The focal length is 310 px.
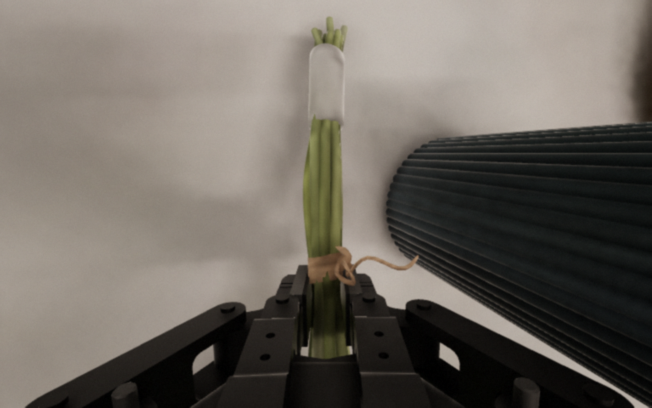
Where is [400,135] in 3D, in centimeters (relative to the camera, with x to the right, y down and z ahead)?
(5.1, -4.7, 21.1)

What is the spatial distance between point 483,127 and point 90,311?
11.04 inches

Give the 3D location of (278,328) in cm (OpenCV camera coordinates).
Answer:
(-1.3, 3.4, 8.5)

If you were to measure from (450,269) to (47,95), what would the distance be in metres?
0.221

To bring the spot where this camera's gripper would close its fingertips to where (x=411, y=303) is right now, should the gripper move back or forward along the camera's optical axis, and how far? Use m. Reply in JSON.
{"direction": "back", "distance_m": 0.042}

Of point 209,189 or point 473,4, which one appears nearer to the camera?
point 209,189

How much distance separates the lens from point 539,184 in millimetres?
111

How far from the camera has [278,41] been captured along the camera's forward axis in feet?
0.593

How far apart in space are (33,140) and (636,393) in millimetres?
265

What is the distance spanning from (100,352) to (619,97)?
0.423 meters

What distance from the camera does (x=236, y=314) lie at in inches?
4.09

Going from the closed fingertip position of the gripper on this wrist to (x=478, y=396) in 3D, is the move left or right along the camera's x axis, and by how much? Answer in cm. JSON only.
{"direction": "right", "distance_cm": 4.1}

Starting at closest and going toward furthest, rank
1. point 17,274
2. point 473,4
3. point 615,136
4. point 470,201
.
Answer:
point 615,136
point 470,201
point 17,274
point 473,4

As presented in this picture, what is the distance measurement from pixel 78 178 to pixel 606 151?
0.761 ft

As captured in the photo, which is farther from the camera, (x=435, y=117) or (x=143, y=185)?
(x=435, y=117)

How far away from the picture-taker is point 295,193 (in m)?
0.197

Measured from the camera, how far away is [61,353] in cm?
17.5

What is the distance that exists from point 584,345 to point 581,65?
0.242 metres

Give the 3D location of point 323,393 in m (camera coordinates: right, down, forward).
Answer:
(0.000, 0.043, 0.070)

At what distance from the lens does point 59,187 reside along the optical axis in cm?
16.3

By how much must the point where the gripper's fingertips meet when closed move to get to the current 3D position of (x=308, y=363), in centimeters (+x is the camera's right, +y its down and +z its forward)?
(-0.5, 0.0, -7.1)

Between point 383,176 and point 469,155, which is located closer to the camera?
point 469,155

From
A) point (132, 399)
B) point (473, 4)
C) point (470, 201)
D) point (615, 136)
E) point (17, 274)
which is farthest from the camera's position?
point (473, 4)

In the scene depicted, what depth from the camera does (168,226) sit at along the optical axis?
0.590 ft

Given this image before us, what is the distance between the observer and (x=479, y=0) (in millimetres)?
211

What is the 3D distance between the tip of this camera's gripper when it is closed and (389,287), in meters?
0.091

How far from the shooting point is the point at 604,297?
0.086 m
